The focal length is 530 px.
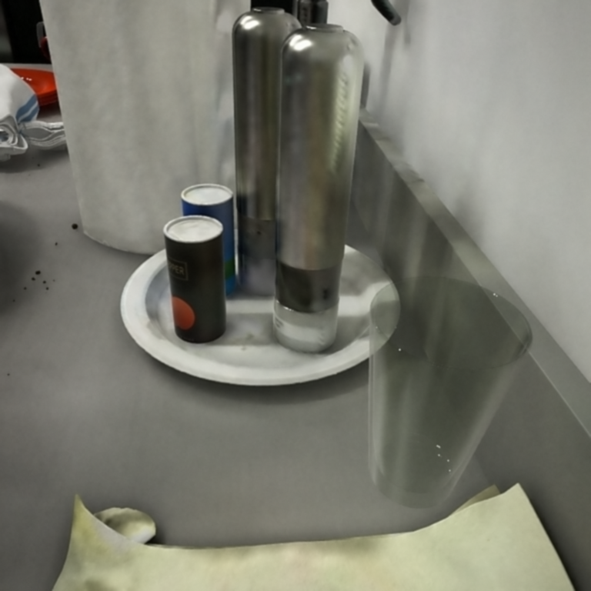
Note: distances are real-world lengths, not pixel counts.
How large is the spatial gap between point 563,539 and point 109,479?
23.9 cm

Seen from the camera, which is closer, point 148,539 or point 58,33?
point 148,539

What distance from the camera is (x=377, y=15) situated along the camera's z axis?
58.6 cm

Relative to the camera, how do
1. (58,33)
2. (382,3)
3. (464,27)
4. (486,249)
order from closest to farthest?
(486,249) < (464,27) < (58,33) < (382,3)

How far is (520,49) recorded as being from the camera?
300 mm

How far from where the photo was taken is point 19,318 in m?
0.428

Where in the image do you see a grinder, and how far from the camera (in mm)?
(326, 67), 287 mm

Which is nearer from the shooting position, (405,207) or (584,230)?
(584,230)

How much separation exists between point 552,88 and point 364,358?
203 millimetres

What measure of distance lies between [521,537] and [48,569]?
0.231 metres

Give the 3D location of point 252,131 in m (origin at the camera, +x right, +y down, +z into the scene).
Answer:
(-0.032, -0.119, 0.384)

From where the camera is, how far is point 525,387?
0.882ft

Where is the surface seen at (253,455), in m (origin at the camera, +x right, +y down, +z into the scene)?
(-0.026, 0.098, 0.324)

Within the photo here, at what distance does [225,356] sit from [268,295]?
8.6 cm

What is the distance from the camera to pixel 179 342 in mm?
407

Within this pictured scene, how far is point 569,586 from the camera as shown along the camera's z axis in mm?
224

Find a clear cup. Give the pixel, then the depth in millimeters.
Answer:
(452, 327), 293 millimeters

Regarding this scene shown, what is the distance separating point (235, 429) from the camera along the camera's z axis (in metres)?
0.340

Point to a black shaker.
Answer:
(190, 284)

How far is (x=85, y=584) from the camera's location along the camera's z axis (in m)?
0.250
